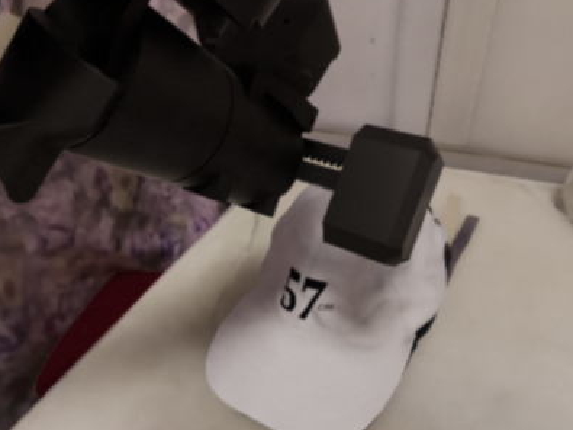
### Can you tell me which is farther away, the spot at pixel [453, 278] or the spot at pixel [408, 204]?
The spot at pixel [453, 278]

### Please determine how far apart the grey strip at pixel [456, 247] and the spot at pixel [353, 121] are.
~391 mm

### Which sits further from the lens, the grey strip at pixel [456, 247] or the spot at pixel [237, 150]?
The grey strip at pixel [456, 247]

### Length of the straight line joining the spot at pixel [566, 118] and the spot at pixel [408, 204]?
~620 mm

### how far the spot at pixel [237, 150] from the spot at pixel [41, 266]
~676 mm

